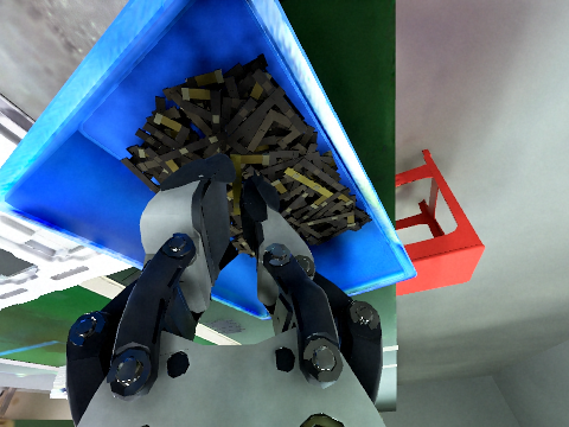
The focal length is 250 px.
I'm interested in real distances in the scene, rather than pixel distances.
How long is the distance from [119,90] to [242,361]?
5.34 inches

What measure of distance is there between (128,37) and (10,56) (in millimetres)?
102

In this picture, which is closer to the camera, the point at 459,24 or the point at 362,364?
the point at 362,364

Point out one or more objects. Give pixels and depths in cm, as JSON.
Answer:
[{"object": "red plastic stool", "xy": [440, 252], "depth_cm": 90.7}, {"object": "small thin strip", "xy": [295, 176], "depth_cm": 15.5}]

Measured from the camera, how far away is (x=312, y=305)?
65 millimetres

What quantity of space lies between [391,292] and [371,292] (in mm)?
30

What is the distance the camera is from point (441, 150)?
1.151 m

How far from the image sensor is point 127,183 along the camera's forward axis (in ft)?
0.476

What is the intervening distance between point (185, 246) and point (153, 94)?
0.095m

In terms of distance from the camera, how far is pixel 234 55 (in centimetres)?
11.6

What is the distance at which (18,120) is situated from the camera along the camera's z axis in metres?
0.116

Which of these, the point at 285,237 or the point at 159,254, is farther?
the point at 285,237

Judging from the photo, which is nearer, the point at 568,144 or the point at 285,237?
the point at 285,237

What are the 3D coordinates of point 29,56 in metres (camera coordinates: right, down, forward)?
(-0.118, -0.073, 0.102)

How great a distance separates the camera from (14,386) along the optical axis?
653mm

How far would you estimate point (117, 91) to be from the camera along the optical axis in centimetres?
11.8

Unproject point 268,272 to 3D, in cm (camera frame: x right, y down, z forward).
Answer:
(-0.6, 2.0, 8.4)

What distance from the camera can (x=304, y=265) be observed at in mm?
89
